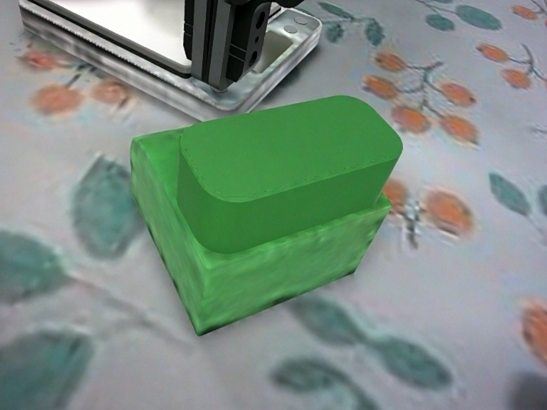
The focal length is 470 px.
What distance is the spot at x=162, y=235 from the camera at?
14.9 cm
What's the extra depth of the spot at x=277, y=53 beyond the spot at x=197, y=137?
11.9 cm
How far off is the green toy block at pixel x=283, y=174 from the spot at x=335, y=156?
1.6 cm
